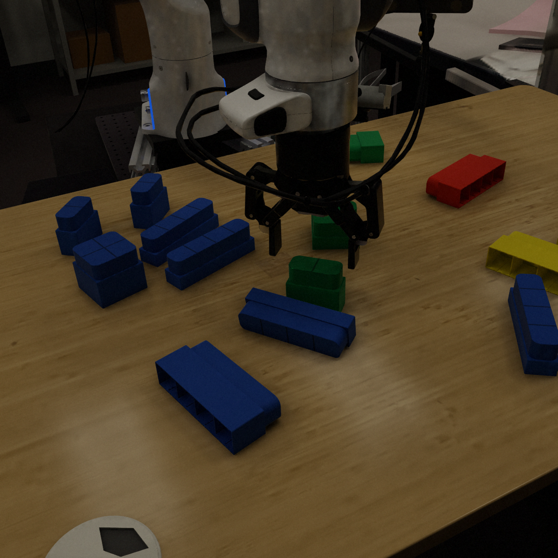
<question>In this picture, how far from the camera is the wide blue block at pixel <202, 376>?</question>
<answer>629 millimetres</answer>
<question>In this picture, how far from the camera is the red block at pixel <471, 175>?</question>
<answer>960 millimetres</answer>
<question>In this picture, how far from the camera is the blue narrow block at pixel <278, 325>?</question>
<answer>700 millimetres</answer>
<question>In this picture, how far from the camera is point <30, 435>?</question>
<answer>618 millimetres</answer>
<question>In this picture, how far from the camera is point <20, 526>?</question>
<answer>536 millimetres</answer>
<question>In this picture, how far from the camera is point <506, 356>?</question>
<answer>682 millimetres</answer>
